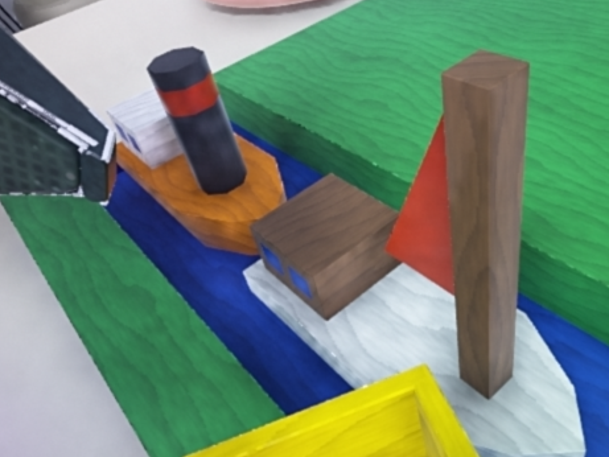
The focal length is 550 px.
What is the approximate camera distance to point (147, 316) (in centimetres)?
14.6

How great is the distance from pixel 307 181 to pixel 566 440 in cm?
13.4

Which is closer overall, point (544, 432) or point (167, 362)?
point (544, 432)

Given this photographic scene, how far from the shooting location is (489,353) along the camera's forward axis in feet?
0.320

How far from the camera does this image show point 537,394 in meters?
0.106

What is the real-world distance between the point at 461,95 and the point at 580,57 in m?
0.159

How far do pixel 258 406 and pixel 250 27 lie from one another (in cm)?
30.1

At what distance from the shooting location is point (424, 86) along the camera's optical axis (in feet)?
0.668

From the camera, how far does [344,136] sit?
0.190 m

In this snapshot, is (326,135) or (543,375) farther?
(326,135)

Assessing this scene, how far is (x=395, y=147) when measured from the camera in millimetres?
178

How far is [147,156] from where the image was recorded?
0.661 ft

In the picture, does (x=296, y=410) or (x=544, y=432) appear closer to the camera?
(x=544, y=432)

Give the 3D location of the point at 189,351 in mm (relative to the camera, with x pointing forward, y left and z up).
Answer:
(133, 27, -30)

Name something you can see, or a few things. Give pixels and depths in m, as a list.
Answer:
- yacht (341, 283): 0.130 m
- tug (219, 208): 0.178 m

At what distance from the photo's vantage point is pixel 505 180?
7.4cm

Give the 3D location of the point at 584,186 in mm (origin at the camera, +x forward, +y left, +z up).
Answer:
(144, -77, 11)

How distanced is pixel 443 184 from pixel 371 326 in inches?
2.10
